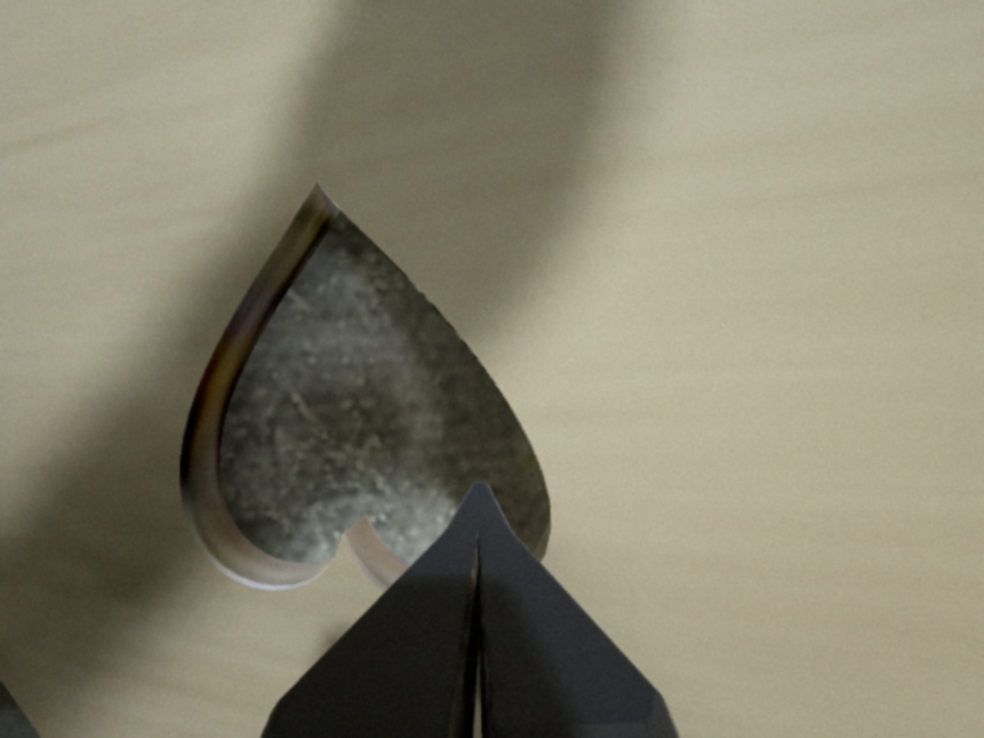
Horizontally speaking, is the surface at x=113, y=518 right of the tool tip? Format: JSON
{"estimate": false}
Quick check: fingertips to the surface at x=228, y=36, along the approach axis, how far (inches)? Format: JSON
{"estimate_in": 2.0}
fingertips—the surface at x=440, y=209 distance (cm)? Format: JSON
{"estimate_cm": 8.9}
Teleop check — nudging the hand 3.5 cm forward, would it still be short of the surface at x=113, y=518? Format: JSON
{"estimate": false}
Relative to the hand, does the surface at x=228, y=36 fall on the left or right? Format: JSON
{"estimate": "left"}
